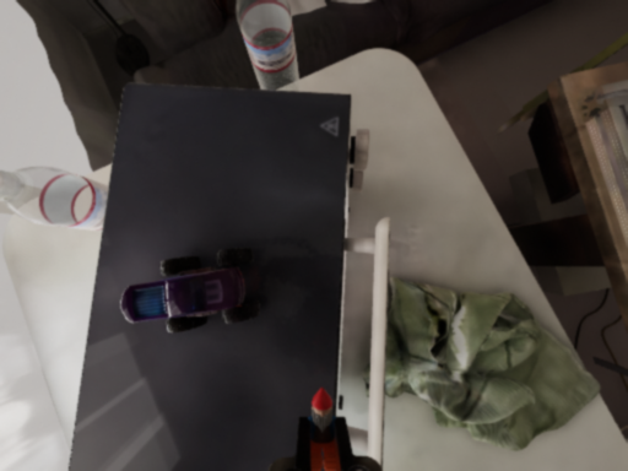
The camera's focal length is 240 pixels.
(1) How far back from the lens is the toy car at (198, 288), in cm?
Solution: 14.5 cm
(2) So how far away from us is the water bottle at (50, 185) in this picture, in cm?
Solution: 24.0 cm
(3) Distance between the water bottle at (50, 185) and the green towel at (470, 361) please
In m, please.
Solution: 0.553 m
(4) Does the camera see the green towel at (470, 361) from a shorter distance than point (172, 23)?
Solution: Yes
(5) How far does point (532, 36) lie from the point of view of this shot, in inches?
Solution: 48.8 in
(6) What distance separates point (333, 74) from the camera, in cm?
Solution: 42.7 cm
